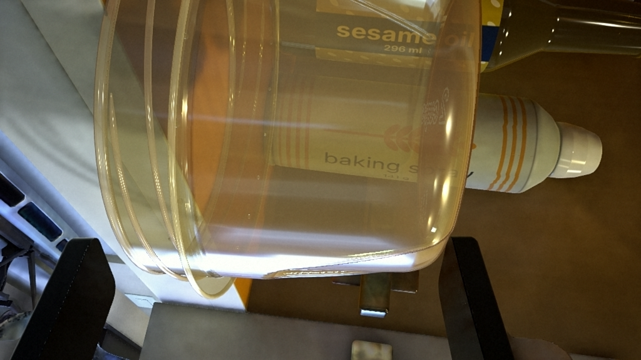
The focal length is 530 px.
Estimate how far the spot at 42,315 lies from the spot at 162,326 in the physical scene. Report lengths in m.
0.19 m.
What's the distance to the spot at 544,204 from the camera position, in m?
0.34 m.
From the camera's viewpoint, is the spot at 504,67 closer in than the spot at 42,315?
No.
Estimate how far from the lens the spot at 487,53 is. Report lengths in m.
0.28 m.
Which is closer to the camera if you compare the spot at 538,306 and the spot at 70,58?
The spot at 70,58.
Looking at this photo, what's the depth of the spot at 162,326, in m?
0.29 m.
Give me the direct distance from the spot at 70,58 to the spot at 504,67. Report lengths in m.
0.34 m.
